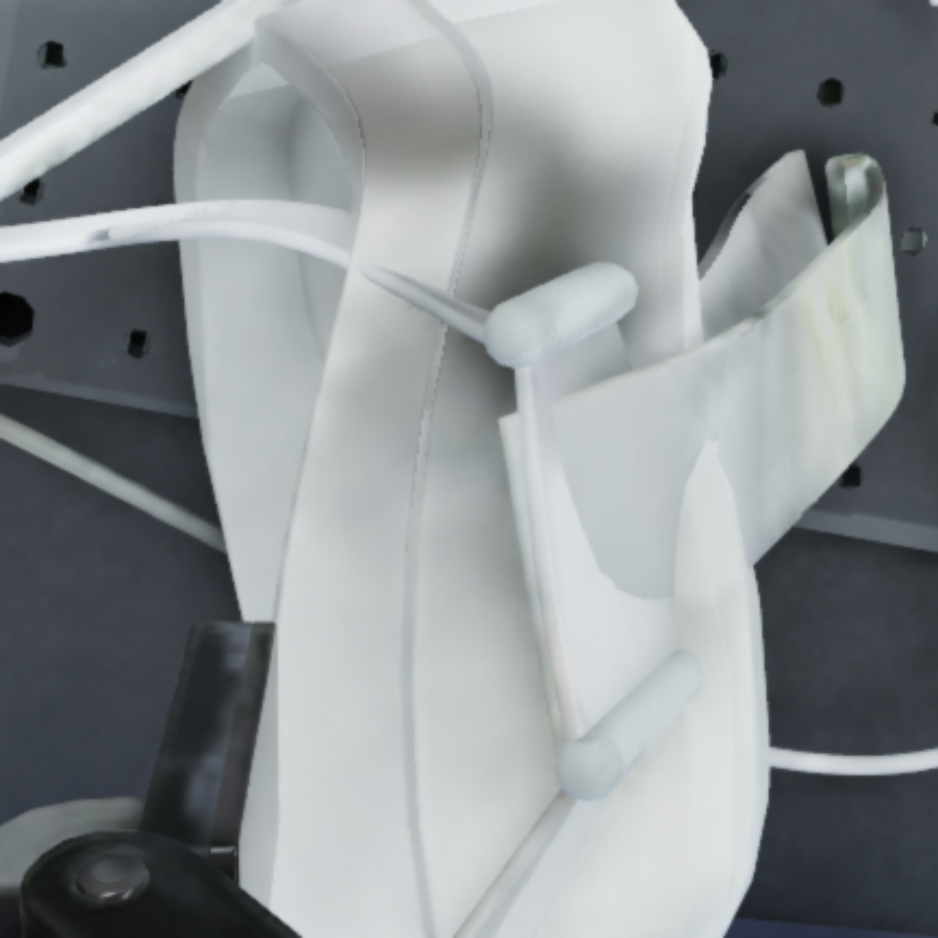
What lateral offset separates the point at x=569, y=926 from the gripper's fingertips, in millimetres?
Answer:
Left: 3 mm.
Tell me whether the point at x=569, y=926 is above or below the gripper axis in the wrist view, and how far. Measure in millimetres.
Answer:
Down: 94 mm.
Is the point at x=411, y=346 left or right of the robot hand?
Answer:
Left.
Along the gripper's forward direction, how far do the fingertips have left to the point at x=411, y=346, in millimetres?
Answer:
107 mm.
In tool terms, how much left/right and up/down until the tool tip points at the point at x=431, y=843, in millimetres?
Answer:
Left: 25 mm and down: 80 mm.
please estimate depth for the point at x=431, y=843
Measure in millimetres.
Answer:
287 mm.
